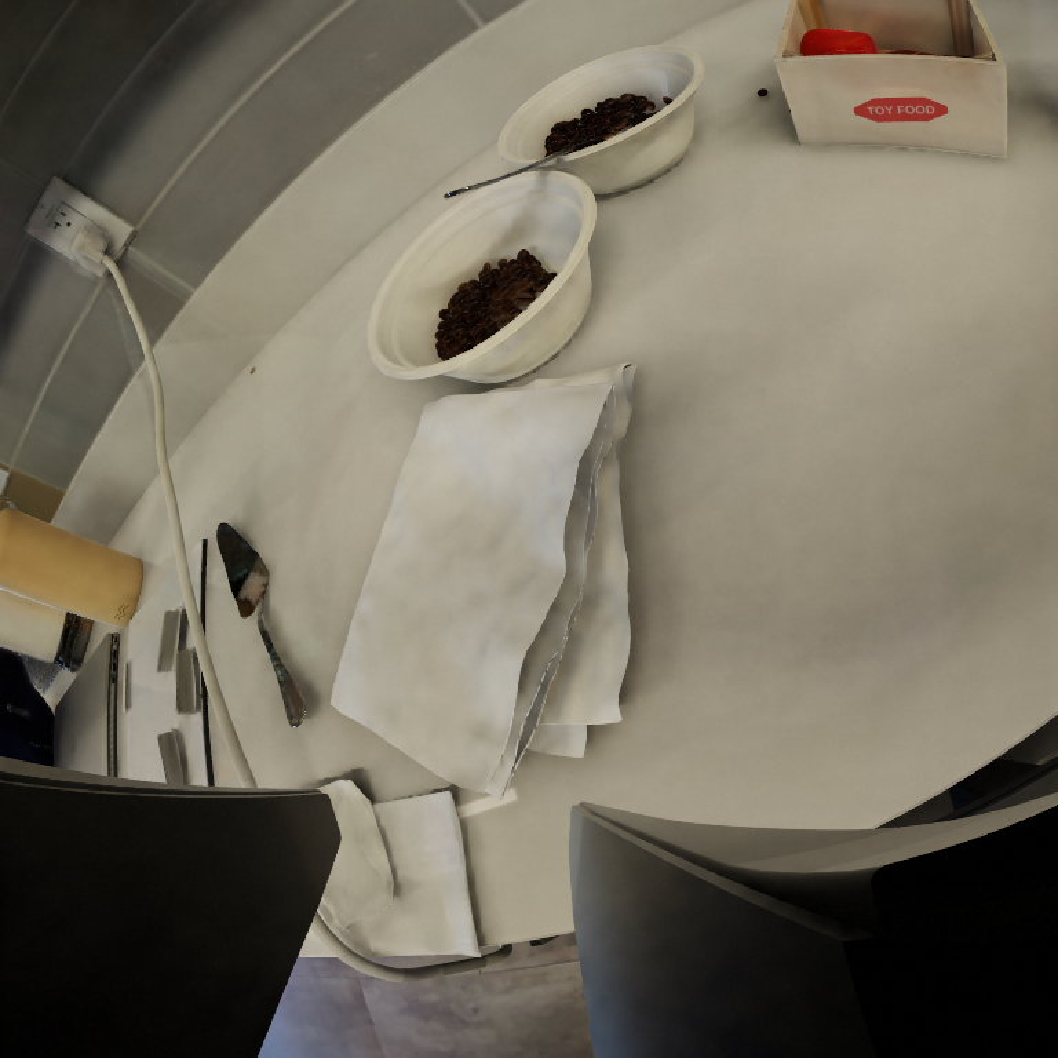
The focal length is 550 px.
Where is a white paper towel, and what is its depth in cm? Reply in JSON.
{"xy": [498, 540], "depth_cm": 24.3}
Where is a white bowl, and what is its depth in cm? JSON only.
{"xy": [436, 261], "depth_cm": 32.5}
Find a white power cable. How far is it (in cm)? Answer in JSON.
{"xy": [205, 656], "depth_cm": 28.7}
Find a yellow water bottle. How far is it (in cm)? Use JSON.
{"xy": [110, 591], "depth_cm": 50.2}
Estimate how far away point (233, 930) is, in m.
0.043
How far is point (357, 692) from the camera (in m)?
0.252
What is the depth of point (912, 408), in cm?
17.9
